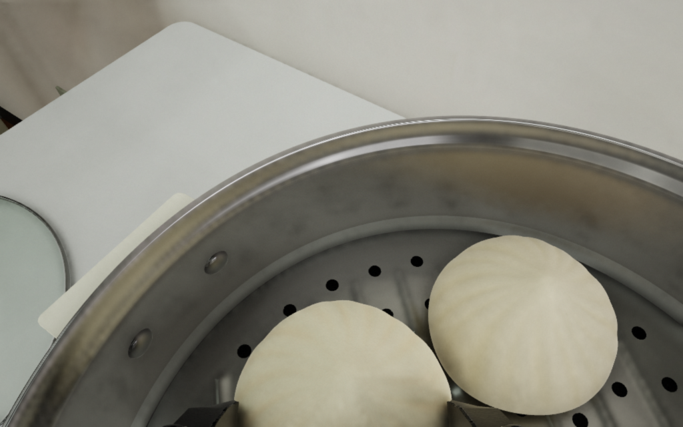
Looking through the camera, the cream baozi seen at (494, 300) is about 7.7 inches away.
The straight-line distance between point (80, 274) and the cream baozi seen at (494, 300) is 14.0 inches.
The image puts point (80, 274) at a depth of 16.0 inches.
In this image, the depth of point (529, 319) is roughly 7.4 inches.
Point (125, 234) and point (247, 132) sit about 6.4 inches from each other.
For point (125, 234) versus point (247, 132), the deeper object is point (247, 132).
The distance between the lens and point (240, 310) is 9.3 inches.
